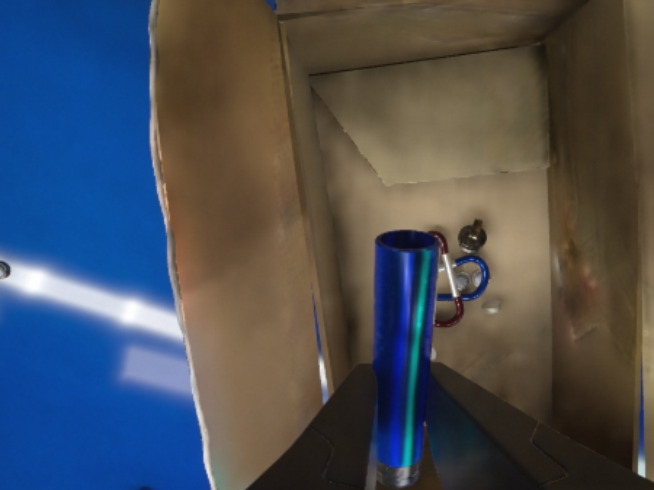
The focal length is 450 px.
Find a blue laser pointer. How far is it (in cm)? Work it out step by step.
Position in the image: (406, 354)
Edges: (372, 357), (432, 360)
Size in pixels = sqrt((432 - 372)^2 + (360 - 357)^2) = 60 px
Actual size: about 1.3 cm
Depth = focal length * actual size / size in pixels = 450 * 1.3 / 60 = 9.8 cm
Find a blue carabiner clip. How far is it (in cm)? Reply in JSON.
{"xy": [474, 294], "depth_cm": 21.0}
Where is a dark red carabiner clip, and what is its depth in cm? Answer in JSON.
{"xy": [452, 323], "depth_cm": 21.0}
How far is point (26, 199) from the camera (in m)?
0.217
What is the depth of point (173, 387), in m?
0.237
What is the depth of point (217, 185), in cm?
12.2
